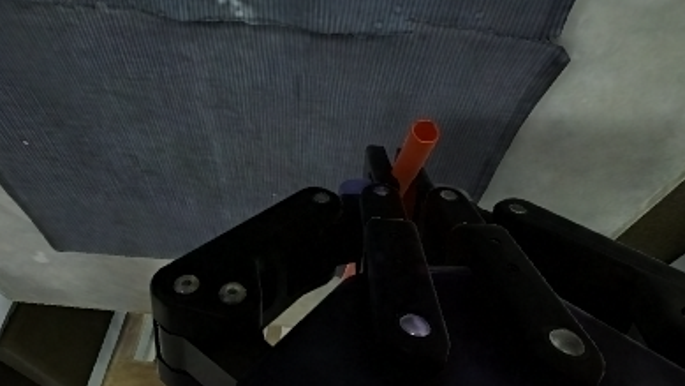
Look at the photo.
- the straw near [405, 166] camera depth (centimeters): 13.3
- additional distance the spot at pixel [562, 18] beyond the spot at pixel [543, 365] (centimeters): 15.9
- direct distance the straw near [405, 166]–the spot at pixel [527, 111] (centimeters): 19.7
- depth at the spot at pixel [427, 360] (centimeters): 7.2
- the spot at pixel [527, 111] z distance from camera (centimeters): 29.3
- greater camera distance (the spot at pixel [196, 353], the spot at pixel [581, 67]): spot at pixel [581, 67]
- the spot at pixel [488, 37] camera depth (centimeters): 24.2
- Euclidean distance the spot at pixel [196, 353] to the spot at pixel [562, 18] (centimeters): 24.8
